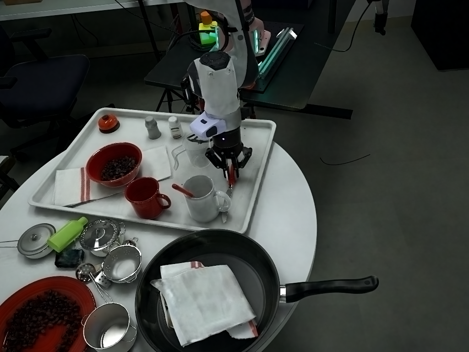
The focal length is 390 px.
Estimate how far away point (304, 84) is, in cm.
129.2
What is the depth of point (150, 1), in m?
2.07
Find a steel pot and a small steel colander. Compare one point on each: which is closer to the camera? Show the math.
Steel pot: pixel (102, 333), depth ≈ 84.8 cm
Small steel colander: pixel (115, 264), depth ≈ 95.4 cm
Compare the depths: 84.8 < 95.4
Closer: steel pot
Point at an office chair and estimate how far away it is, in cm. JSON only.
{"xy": [44, 95], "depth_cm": 203.0}
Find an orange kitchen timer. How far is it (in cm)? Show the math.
Location: (106, 124)
Edges: (98, 128), (117, 119)
Apparent size = √((117 - 98)² + (128 - 119)²) = 21 px
Real size ≈ 6.9 cm
Depth = focal length × real size / apparent size = 390 × 6.9 / 21 = 128.1 cm
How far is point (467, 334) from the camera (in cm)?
143.6
